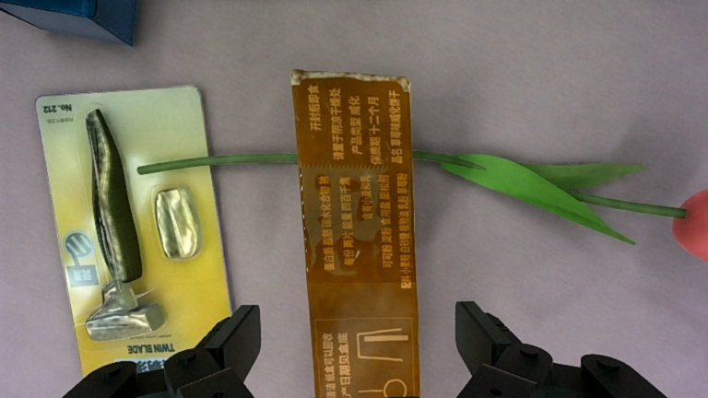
What's the z-distance of the brown cookie box at (374, 288) from the camera (meters)? Round it.
Maybe 0.14 meters.
If you stretched a string from the red tulip at (491, 175) straight to the brown cookie box at (374, 288), how long would it be (meters)? Round it.
It's about 0.10 meters.
For this image, determine the depth of the red tulip at (491, 175). Report lengths in meters. Round it.
Its depth is about 0.18 meters.
